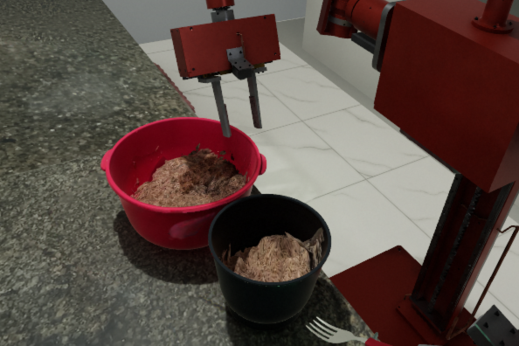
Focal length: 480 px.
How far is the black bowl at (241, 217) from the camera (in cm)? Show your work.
True size ≈ 22.9 cm
Edge pixels: (235, 317), (289, 196)
Size in pixels = √((289 - 235)² + (317 - 196)²) = 133 px
Distance from the camera = focal length × true size / size in pixels = 480 × 22.9 / 133 = 82.6 cm
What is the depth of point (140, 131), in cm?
101.1
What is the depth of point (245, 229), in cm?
88.4
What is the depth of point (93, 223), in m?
1.003
